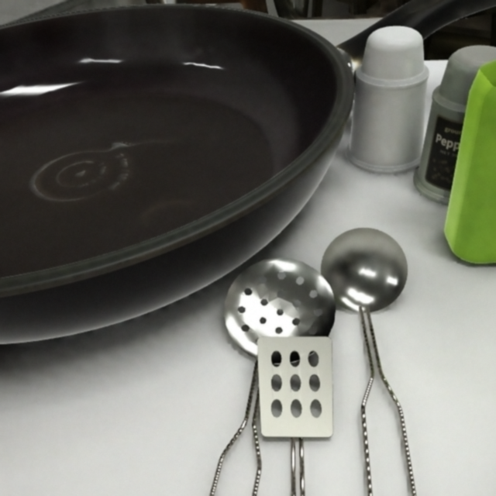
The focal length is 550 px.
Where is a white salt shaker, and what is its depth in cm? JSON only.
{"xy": [384, 122], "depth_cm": 29.4}
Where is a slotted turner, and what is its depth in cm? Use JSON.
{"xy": [269, 427], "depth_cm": 19.1}
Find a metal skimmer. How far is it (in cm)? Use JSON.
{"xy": [257, 331], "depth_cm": 22.5}
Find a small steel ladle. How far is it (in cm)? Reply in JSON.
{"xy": [356, 277], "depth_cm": 23.9}
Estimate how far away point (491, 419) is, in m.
0.190
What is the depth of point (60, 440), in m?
0.199
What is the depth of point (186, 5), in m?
0.402
